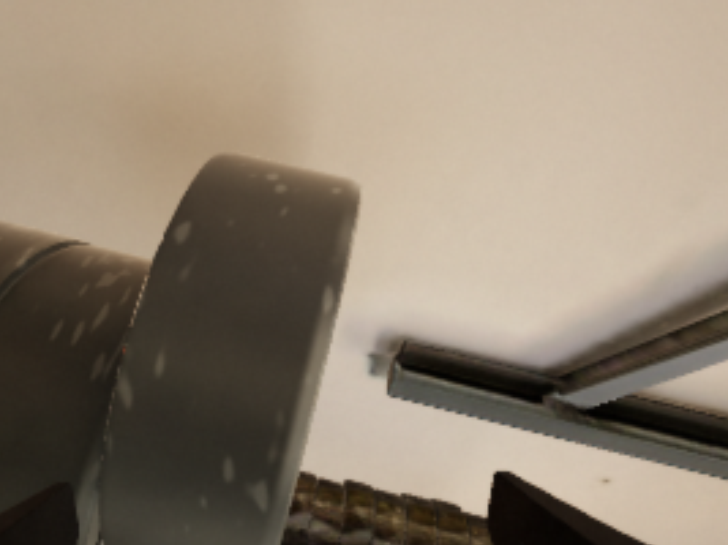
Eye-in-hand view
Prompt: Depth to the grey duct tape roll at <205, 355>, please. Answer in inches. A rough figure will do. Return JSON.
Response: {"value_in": 5}

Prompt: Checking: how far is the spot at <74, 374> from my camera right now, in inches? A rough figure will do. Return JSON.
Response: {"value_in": 6}

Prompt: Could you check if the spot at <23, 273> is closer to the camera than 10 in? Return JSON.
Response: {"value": true}

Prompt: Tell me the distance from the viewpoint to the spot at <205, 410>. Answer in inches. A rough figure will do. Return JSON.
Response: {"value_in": 5}

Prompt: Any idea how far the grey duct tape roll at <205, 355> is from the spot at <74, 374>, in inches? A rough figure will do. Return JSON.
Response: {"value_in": 2}

